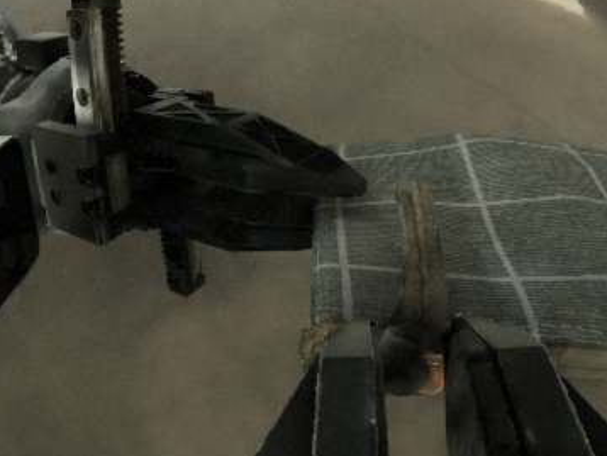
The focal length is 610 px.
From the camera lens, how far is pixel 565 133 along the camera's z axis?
0.33 metres

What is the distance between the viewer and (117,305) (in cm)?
27.9

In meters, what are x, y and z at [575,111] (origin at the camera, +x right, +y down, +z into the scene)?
(0.167, -0.070, 0.345)

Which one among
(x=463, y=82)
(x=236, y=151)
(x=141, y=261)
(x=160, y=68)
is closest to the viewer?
(x=236, y=151)

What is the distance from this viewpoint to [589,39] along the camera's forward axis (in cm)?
39.4

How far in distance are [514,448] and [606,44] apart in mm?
416

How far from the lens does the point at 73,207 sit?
7.21 inches

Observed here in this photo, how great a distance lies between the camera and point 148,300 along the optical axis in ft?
0.92

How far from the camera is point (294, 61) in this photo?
392 millimetres

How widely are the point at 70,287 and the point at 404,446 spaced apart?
0.17 metres

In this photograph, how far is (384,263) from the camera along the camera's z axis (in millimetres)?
134

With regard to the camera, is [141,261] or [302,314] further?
[141,261]

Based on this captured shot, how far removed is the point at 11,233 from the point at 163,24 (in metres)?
0.31

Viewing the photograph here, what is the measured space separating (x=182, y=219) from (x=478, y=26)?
31.4 cm

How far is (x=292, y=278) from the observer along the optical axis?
0.930ft

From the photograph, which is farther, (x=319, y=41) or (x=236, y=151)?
(x=319, y=41)

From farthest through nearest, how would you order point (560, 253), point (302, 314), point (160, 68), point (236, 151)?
1. point (160, 68)
2. point (302, 314)
3. point (236, 151)
4. point (560, 253)

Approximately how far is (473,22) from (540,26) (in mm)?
50

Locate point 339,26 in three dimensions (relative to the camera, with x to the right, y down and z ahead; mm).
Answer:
(25, -143, 416)

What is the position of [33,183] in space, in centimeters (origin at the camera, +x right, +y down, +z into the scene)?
(-9.1, -1.3, 19.2)

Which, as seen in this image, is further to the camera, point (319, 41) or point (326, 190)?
point (319, 41)

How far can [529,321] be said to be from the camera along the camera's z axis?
0.12 metres

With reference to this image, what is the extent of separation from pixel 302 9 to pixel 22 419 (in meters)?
0.34
